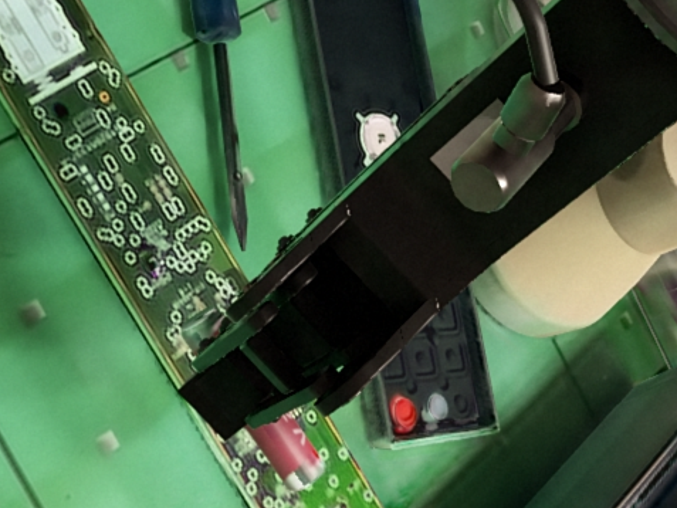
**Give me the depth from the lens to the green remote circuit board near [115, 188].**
The green remote circuit board near [115, 188] lies at roughly 0.390 m from the camera.

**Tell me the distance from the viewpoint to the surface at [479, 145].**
Measured from the camera, the surface at [479, 145] is 0.222 m away.

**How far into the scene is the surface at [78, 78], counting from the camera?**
The distance between the lens and the surface at [78, 78] is 0.390 m.

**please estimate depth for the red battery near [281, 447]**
The range from the camera to the red battery near [281, 447] is 0.340 m.

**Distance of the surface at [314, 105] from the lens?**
The surface at [314, 105] has a depth from the camera of 0.444 m.

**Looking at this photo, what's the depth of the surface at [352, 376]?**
The surface at [352, 376] appears at a camera distance of 0.262 m.

